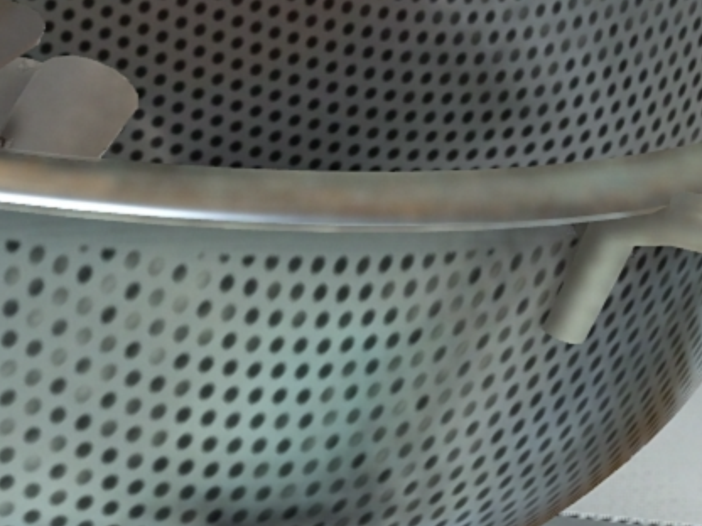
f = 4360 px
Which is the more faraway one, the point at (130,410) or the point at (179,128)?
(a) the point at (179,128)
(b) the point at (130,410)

a

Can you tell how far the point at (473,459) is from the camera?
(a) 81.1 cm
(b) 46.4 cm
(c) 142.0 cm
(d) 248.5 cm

b

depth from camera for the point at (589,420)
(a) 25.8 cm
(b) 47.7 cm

b

